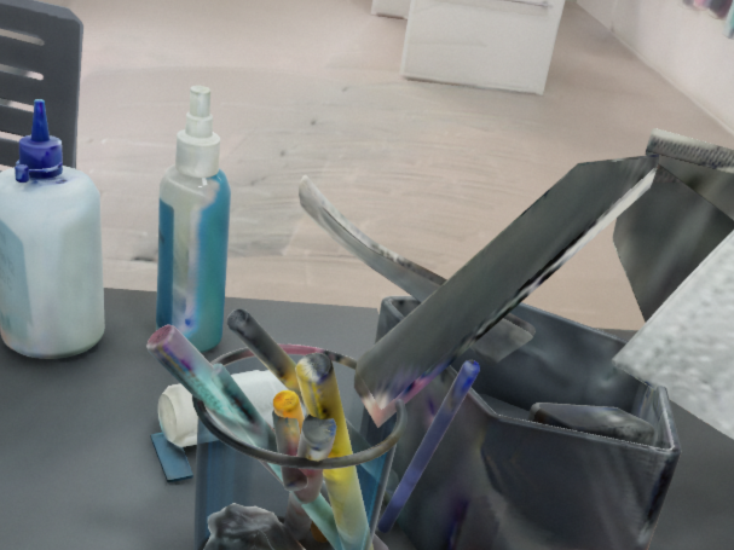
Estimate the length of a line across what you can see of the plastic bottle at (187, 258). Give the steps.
Real size ≈ 3.9 cm
Opposite edges: (158, 257), (227, 260)
Size in the image = √((227 - 158)² + (260 - 257)²) = 69 px
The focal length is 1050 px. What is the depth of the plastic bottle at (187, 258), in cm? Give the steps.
Depth = focal length × real size / size in the image = 1050 × 3.9 / 69 = 59.3 cm
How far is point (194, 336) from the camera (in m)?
0.627
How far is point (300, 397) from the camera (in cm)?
44.4
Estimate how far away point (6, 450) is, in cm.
52.7
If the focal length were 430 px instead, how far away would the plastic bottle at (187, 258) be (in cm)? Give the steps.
Depth = focal length × real size / size in the image = 430 × 3.9 / 69 = 24.3 cm
